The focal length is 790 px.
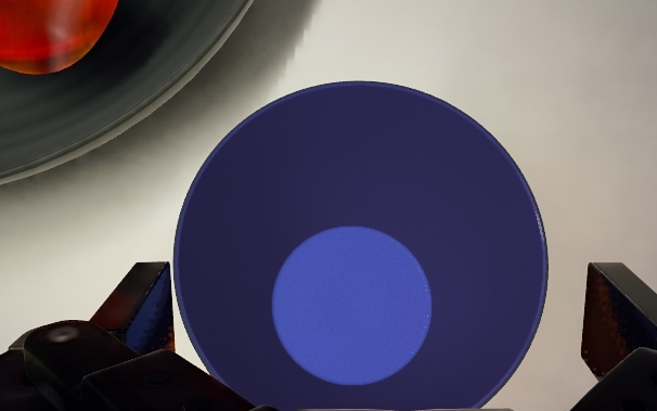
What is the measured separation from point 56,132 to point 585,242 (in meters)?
0.178

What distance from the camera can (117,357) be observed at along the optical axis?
4.38 inches

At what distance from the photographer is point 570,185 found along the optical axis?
0.269 metres

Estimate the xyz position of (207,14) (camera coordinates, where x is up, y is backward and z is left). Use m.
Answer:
(0.065, -0.270, 0.041)

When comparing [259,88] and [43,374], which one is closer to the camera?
[43,374]

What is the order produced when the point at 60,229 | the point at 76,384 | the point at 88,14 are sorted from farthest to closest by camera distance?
1. the point at 60,229
2. the point at 88,14
3. the point at 76,384

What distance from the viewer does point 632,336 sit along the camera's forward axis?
0.450ft

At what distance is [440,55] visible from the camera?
281 millimetres

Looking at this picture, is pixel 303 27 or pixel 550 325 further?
pixel 303 27

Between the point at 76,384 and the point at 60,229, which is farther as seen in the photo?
the point at 60,229

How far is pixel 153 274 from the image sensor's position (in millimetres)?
153

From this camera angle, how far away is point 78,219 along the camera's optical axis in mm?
267

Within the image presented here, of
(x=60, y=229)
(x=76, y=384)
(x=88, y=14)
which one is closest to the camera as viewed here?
(x=76, y=384)

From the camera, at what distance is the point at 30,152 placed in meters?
0.254

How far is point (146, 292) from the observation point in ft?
0.474

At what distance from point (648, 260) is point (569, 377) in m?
0.048

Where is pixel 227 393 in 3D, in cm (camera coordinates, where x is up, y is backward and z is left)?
(-2.2, -9.3, 1.2)

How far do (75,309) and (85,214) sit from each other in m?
0.032

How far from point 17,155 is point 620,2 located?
8.45 inches

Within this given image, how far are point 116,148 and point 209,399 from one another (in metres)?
0.196

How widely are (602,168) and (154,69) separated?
15.5 cm

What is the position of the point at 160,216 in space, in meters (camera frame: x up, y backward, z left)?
(-0.004, -0.267, 0.056)

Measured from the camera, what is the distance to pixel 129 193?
269 millimetres
